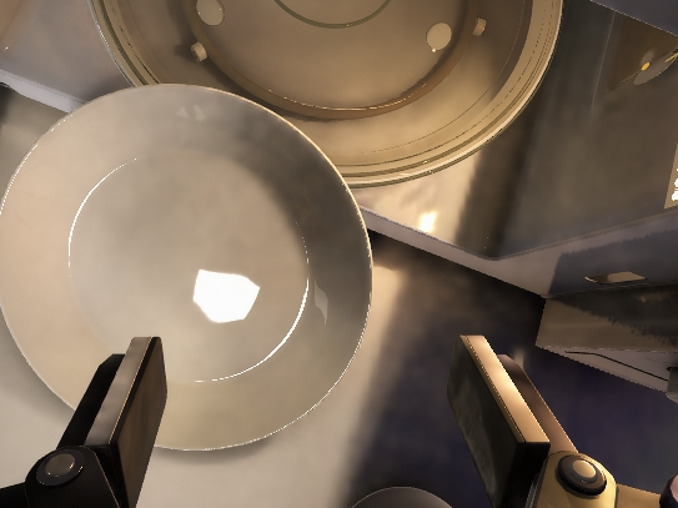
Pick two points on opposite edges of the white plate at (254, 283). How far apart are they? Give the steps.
Real size ≈ 18.9 cm
Edges: (7, 186), (360, 343)
Apparent size = √((360 - 7)² + (343 - 186)²) = 386 px
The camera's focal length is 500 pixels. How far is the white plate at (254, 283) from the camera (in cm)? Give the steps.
Depth = focal length · real size / apparent size = 500 · 18.9 / 386 = 24.5 cm
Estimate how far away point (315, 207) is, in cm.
24.6
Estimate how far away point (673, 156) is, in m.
0.170
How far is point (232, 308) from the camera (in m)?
0.266
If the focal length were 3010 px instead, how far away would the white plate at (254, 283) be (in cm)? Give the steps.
Depth = focal length · real size / apparent size = 3010 · 18.9 / 386 = 147.4 cm
